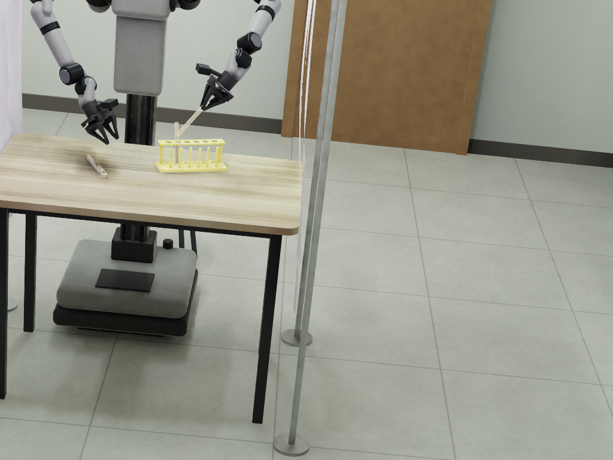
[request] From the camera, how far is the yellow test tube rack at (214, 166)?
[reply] 4.42 m
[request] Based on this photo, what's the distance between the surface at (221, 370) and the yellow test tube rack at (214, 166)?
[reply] 0.76 m
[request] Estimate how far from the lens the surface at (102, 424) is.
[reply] 4.27 m
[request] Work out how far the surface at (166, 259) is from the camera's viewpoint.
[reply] 5.01 m
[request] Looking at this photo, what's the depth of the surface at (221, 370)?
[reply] 4.67 m
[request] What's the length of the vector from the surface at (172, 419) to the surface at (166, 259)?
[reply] 0.84 m
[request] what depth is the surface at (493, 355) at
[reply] 4.99 m
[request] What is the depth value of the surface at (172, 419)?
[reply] 4.34 m
